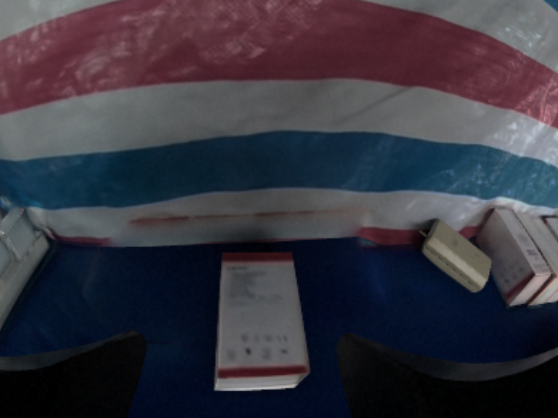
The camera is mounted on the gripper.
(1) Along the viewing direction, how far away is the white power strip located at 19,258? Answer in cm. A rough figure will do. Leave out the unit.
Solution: 24
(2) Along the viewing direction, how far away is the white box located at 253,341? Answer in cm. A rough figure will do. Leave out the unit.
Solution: 21
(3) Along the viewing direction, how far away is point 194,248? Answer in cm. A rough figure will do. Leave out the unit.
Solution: 33
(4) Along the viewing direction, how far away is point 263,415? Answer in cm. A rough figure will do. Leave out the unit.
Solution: 20
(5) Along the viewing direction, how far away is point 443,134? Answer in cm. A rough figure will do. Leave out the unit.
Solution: 28
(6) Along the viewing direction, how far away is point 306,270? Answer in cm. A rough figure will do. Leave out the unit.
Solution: 32
